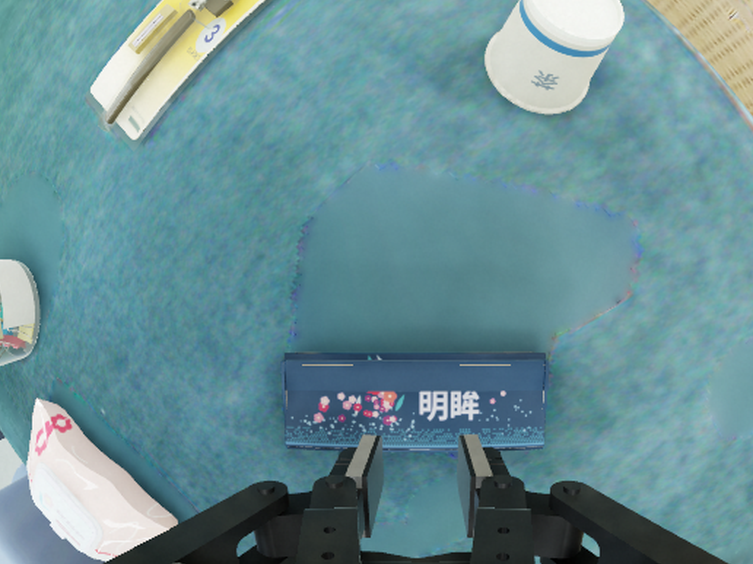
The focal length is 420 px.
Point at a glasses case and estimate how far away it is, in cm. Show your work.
Position in the image: (384, 382)
Opposite edges: (283, 402), (546, 402)
Size in pixels = 546 - 283 = 263 px
True size ≈ 15.4 cm
Depth = focal length * true size / size in pixels = 420 * 15.4 / 263 = 24.6 cm
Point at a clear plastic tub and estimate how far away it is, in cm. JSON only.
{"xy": [18, 306], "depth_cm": 23.2}
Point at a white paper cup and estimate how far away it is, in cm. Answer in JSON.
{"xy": [561, 25], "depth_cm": 15.5}
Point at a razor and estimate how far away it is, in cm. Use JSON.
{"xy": [136, 94], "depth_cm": 22.6}
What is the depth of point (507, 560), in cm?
6.8
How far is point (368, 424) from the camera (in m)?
0.23
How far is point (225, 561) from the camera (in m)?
0.08
